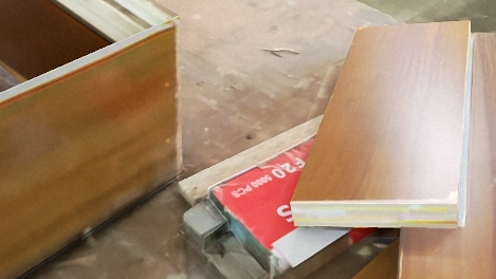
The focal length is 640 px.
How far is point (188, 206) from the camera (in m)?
0.39
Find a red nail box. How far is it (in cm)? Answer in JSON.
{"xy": [254, 197], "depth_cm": 36.9}
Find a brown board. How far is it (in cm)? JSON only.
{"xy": [401, 172], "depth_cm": 34.9}
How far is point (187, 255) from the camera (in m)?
0.36
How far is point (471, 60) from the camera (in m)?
0.48
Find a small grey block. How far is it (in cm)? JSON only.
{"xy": [206, 224], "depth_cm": 35.7}
